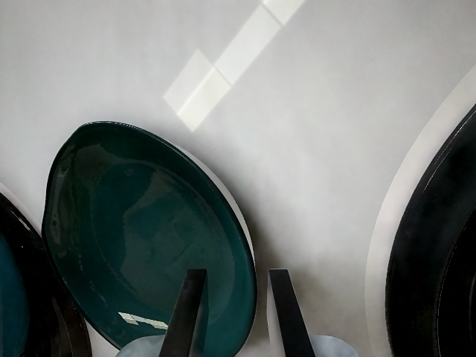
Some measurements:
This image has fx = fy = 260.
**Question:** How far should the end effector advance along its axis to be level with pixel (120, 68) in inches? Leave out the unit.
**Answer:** 2.0

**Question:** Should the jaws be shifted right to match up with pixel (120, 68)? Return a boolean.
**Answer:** false

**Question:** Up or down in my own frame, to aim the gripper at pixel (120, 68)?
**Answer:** up

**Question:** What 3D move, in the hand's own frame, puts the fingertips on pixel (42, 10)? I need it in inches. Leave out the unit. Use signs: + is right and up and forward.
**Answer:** (-3.9, 4.5, 2.8)

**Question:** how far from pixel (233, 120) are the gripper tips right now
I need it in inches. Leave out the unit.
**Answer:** 2.6

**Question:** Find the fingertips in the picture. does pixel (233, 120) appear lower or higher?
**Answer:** higher

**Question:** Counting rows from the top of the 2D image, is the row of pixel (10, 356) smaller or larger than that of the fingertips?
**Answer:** larger

